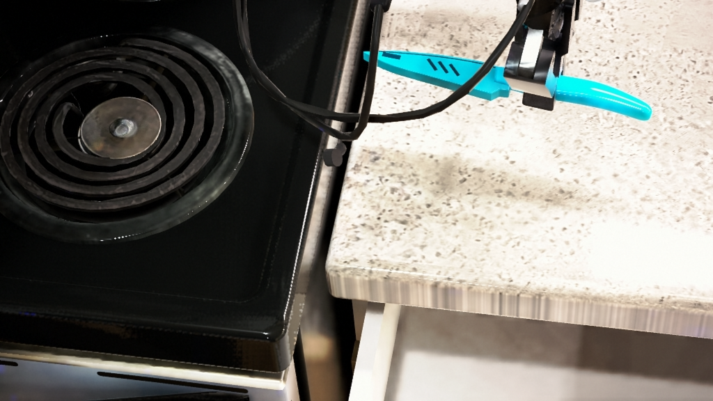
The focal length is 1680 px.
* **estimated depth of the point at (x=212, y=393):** 106.1 cm
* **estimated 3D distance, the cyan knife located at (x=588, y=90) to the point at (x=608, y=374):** 22.5 cm
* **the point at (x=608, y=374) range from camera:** 120.3 cm
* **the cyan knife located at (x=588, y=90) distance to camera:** 109.7 cm
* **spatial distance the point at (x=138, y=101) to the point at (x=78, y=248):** 11.7 cm
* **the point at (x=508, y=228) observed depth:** 111.5 cm
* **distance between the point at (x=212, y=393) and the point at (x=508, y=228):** 22.4 cm
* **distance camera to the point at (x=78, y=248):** 106.2 cm
